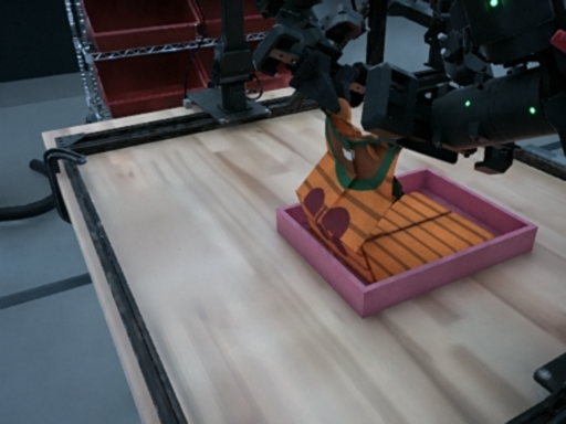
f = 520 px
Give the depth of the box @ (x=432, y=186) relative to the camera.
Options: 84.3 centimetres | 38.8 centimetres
84.3 centimetres
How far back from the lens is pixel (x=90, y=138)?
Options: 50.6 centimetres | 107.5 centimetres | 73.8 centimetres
107.5 centimetres
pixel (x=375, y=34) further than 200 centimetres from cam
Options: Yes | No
No
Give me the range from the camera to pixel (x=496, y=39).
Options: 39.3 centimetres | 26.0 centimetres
39.3 centimetres
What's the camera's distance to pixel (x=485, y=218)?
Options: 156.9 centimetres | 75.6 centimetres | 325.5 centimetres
75.6 centimetres
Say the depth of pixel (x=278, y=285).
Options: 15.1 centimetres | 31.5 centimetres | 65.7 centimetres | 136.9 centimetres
65.7 centimetres
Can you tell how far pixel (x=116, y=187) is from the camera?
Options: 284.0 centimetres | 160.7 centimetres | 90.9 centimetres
90.9 centimetres
